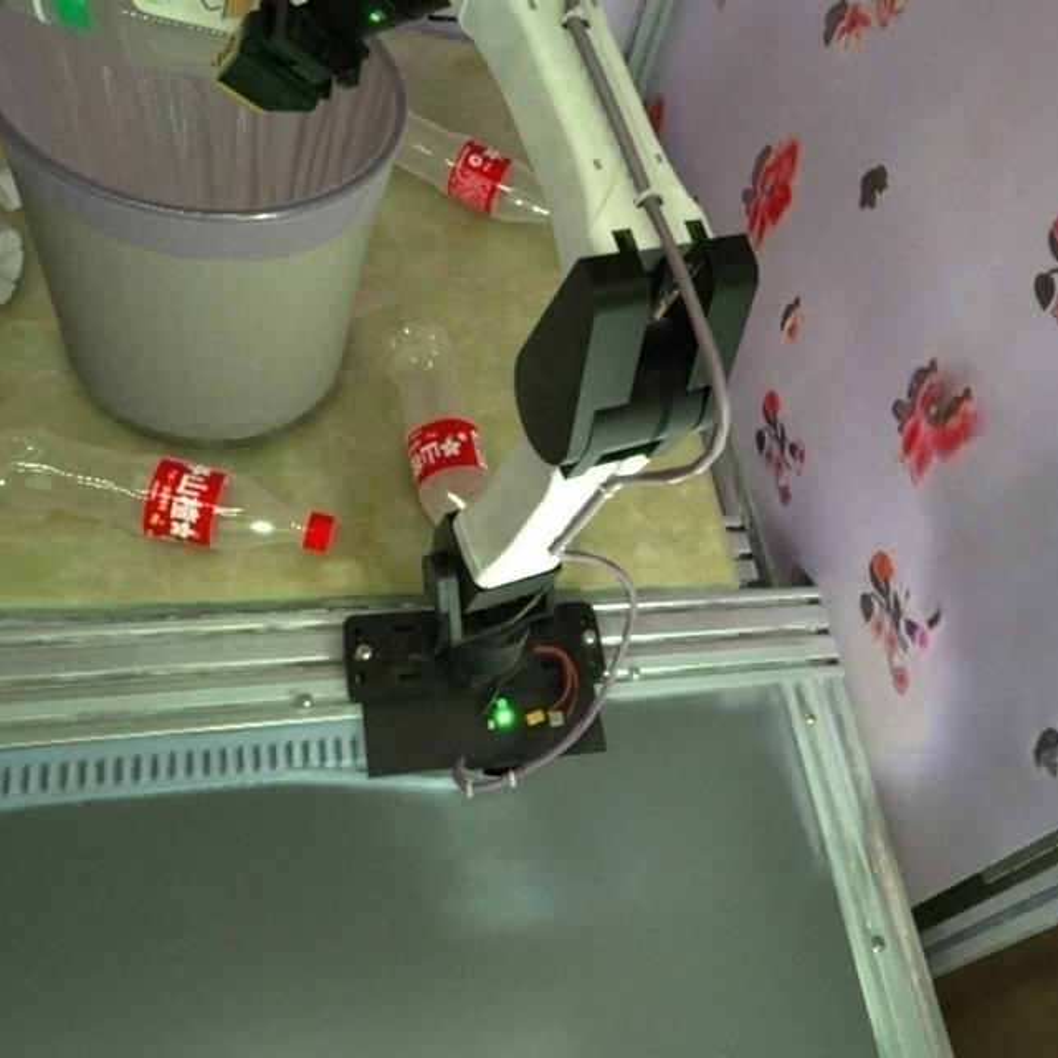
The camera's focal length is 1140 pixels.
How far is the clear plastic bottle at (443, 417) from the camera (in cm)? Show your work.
Actual size ~ 5.2 cm
Edge pixels: (406, 427), (468, 411)
Size in pixels = sqrt((468 - 406)**2 + (427 - 411)**2) = 64 px
Distance = focal length * actual size / size in pixels = 1140 * 5.2 / 64 = 92.6 cm
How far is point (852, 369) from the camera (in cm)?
98.2
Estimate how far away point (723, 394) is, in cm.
52.1
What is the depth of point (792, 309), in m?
1.077
